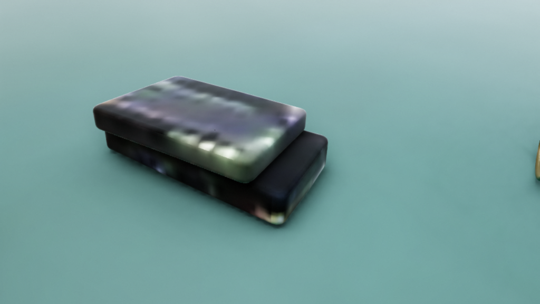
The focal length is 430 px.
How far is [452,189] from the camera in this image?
14.9cm

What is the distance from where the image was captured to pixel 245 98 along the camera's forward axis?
158 millimetres

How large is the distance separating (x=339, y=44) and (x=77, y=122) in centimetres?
18.1

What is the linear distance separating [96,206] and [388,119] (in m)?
0.128

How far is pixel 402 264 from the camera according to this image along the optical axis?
11.7 centimetres

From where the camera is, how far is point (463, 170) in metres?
0.160

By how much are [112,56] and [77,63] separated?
21 mm

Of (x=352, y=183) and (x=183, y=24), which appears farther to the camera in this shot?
(x=183, y=24)

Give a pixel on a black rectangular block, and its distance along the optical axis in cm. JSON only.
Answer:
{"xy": [242, 130], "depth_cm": 13.6}

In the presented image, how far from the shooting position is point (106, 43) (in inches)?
10.80

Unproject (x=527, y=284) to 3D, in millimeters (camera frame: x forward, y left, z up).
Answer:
(113, -67, -35)

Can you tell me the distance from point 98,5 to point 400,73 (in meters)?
0.258

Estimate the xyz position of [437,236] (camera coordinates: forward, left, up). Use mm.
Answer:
(128, -49, -25)

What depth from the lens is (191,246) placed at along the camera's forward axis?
0.120 metres

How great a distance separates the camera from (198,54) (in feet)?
0.863

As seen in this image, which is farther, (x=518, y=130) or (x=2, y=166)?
(x=518, y=130)

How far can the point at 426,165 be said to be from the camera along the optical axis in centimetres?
16.2

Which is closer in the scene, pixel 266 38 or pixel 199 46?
pixel 199 46
